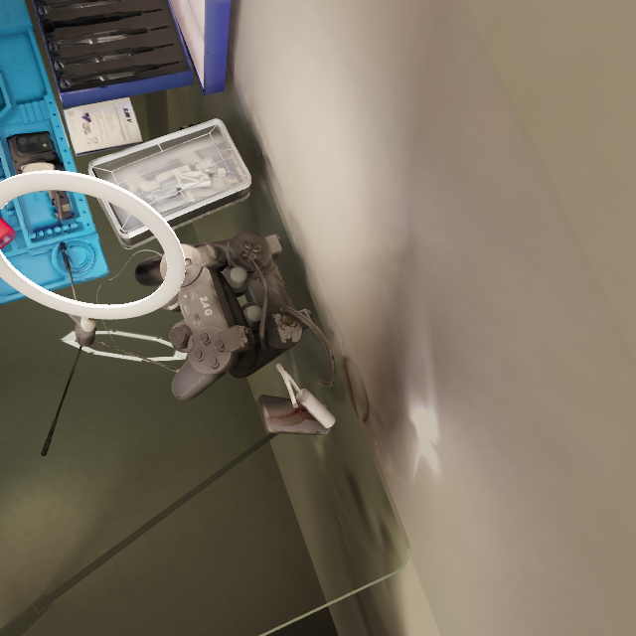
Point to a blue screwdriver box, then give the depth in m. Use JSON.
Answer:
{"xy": [172, 71], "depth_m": 0.710}

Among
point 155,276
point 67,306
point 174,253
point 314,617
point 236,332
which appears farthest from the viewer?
point 314,617

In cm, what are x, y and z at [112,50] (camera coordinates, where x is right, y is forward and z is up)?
(-23.7, 70.1, 30.9)

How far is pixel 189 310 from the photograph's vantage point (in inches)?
23.64

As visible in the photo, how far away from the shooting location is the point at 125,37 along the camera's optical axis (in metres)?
0.712

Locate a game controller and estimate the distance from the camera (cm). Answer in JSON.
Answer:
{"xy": [212, 359], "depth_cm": 58.3}

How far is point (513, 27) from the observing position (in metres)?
0.281

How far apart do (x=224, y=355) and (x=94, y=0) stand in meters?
0.467

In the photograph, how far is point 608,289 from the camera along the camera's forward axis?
275mm

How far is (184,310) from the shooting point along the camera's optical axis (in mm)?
601

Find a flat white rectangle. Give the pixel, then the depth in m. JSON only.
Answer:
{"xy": [114, 132], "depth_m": 0.693}

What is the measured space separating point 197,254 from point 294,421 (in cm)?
19.5

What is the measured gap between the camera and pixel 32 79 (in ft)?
2.264

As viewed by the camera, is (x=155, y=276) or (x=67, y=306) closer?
(x=67, y=306)

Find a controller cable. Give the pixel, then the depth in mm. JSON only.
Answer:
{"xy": [284, 309], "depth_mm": 629}

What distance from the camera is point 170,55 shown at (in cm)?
71.4

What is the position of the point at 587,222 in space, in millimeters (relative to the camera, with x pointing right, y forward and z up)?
(122, 275, 43)

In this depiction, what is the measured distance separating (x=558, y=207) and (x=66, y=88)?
590 mm

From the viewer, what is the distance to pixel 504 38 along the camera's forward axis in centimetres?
28.9

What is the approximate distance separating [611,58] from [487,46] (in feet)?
0.258

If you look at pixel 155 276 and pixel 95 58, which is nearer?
pixel 155 276
